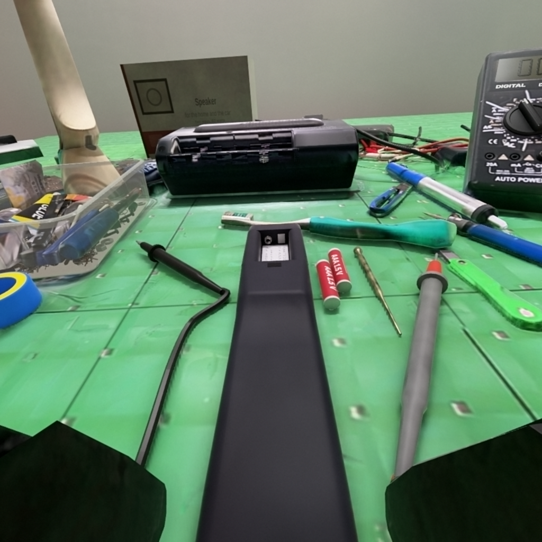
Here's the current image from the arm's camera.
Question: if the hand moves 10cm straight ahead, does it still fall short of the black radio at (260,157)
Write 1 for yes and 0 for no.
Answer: 1

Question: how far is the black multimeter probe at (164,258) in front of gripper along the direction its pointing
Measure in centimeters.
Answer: About 13.5cm

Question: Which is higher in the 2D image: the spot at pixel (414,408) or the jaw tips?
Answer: The spot at pixel (414,408)

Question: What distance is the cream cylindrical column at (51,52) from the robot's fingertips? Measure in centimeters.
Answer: About 41.6cm

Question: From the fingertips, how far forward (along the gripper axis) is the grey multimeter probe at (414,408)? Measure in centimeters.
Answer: About 3.4cm

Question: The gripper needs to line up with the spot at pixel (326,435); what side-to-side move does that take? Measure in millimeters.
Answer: 19mm to the right

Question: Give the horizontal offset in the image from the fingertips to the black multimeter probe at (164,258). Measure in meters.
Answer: 0.082m to the left

